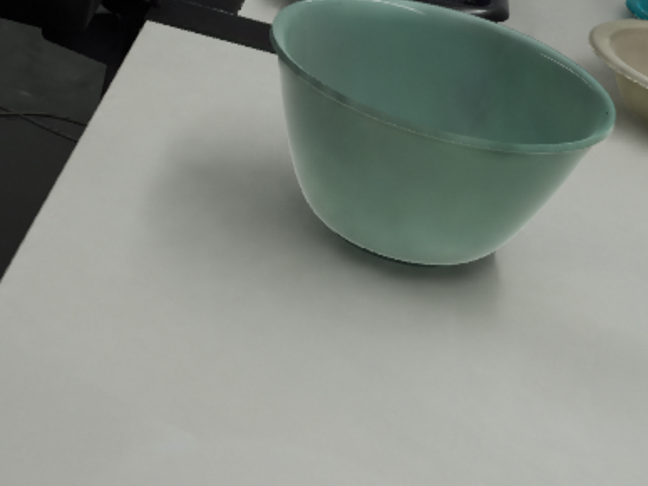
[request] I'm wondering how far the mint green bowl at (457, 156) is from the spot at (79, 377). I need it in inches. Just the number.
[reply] 7.5
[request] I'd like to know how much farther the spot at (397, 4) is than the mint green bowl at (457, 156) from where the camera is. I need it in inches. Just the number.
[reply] 5.2
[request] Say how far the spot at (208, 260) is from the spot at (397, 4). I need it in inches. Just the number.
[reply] 7.4
